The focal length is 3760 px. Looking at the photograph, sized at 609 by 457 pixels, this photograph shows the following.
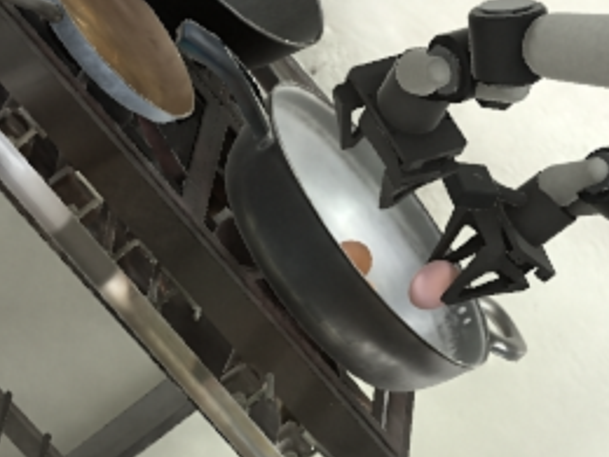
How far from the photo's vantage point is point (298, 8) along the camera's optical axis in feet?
12.359

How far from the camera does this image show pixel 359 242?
11.681 ft

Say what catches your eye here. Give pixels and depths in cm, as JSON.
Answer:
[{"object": "frying pan", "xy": [127, 41], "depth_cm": 353.6}]

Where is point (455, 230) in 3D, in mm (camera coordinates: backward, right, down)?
(-3518, 141, 2)

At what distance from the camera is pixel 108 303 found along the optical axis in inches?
133.92

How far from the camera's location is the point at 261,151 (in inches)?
135.41

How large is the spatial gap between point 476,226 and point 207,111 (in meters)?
0.293

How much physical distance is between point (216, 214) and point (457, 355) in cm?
28.5

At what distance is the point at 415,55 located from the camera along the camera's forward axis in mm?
3076

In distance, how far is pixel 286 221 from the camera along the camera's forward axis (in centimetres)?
339.8

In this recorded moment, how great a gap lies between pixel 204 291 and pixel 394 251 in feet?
1.135

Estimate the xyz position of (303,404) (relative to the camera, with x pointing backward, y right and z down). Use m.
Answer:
(-3.425, -0.001, 0.160)

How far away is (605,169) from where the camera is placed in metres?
3.427

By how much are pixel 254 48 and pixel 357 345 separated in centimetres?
34.7

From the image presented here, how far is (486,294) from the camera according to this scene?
3.515 m
